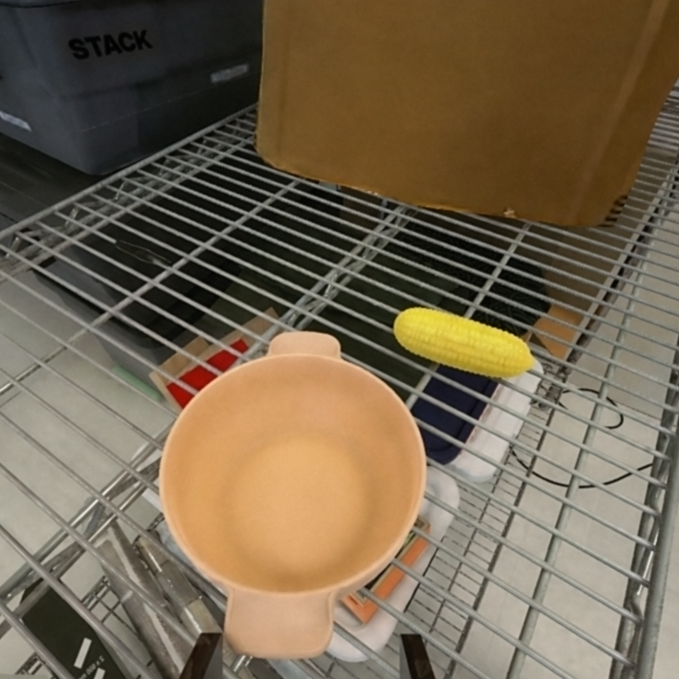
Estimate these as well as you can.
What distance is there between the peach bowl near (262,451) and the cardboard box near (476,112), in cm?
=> about 33.5 centimeters
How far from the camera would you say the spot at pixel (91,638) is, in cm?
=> about 59.6 centimeters
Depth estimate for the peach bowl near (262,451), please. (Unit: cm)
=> about 26.3 centimeters
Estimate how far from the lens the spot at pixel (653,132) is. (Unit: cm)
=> about 58.1 centimeters
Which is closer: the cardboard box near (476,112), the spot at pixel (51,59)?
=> the cardboard box near (476,112)
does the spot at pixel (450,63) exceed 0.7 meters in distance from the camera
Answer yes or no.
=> no
